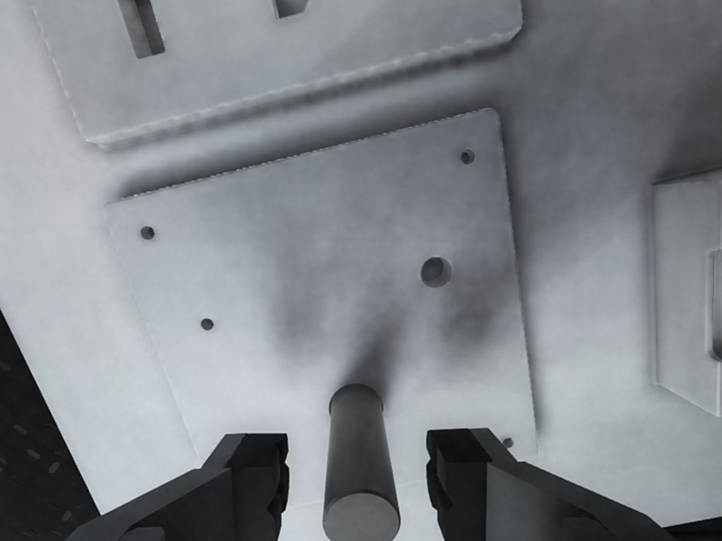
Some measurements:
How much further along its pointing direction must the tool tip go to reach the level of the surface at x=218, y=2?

Estimated 0.5 centimeters.

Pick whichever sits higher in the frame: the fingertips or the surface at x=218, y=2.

The surface at x=218, y=2 is higher in the frame.

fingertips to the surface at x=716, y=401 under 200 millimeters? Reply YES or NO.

YES.

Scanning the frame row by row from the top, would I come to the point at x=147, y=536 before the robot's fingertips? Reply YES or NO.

NO.

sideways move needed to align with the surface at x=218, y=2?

Maybe 3.4 centimeters left.

